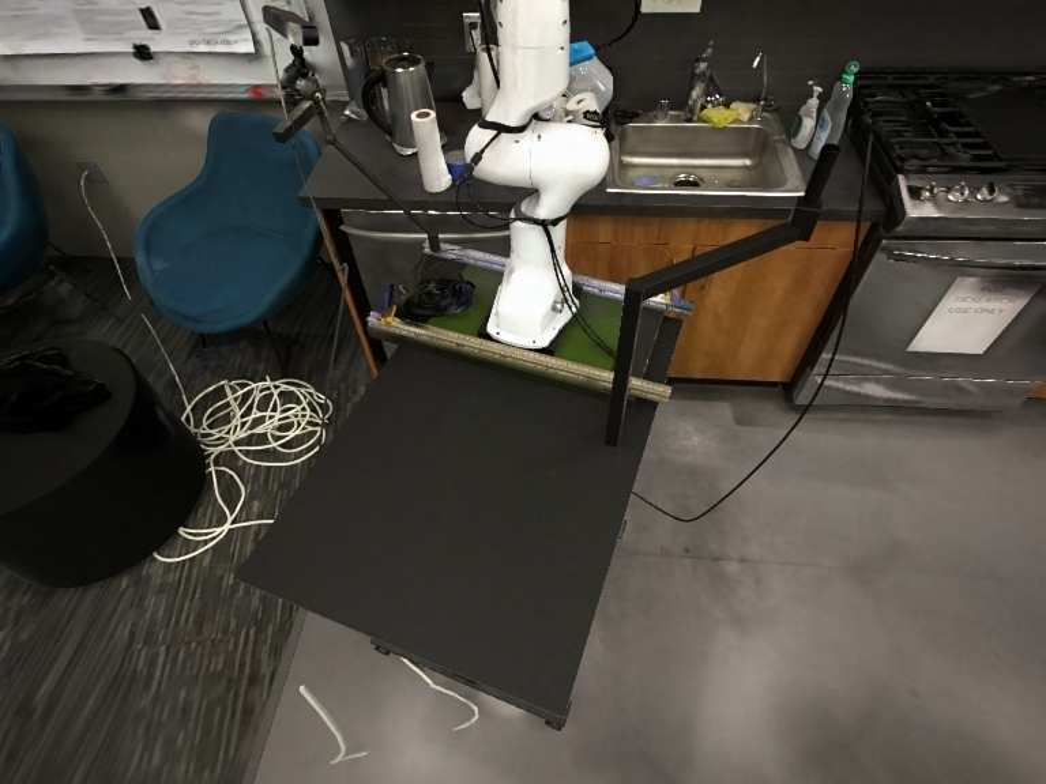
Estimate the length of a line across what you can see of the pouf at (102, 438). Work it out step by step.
Actual size: about 75.5 cm
Opposite edges: (102, 341), (102, 581)
Size in the image = 581 - 341 = 240 px
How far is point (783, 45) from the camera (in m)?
1.787
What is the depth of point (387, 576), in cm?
93.5
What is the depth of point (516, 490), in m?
1.026
